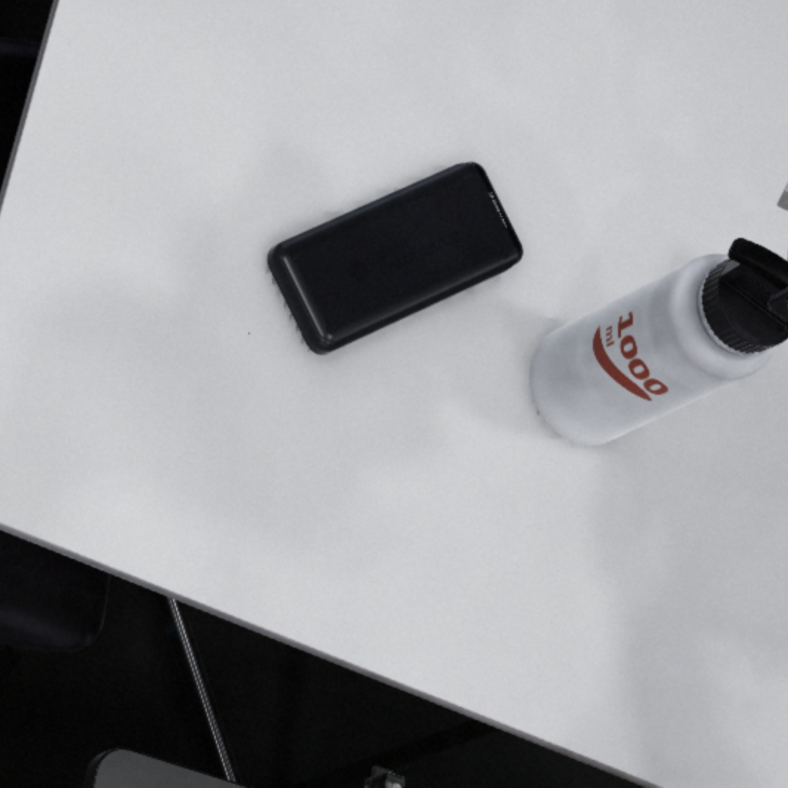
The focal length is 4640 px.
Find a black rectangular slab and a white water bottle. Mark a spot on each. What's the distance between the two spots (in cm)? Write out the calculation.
Black rectangular slab: at (423, 257), depth ≈ 334.4 cm
White water bottle: at (612, 354), depth ≈ 328.3 cm
Offset in the image plane ≈ 14.9 cm
Depth offset = 334.4 − 328.3 = 6.1 cm
Total distance = √(offset in the image plane² + depth offset²) = √(14.9² + 6.1²) = 16.1 cm
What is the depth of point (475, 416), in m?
3.351
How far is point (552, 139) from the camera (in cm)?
345.5
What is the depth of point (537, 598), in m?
3.331
